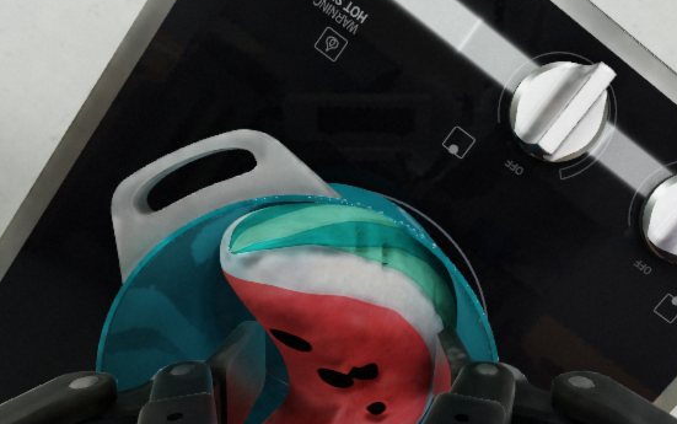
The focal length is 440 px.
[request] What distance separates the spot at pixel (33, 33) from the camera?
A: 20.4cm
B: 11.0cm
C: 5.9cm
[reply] A: 20.4cm
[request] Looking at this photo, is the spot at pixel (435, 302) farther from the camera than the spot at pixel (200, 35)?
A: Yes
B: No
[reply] B: No
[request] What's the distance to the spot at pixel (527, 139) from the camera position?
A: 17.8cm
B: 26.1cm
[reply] A: 17.8cm
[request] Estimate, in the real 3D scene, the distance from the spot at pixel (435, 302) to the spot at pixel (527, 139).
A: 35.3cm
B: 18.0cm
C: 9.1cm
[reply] C: 9.1cm
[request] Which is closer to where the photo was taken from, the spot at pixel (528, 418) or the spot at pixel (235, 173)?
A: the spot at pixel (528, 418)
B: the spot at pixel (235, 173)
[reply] A: the spot at pixel (528, 418)
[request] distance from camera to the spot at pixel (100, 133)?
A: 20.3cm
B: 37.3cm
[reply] A: 20.3cm
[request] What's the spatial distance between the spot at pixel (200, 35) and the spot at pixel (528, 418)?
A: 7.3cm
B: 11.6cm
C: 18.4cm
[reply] C: 18.4cm
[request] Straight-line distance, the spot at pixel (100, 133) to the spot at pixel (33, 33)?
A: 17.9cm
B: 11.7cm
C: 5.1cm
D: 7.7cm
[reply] C: 5.1cm
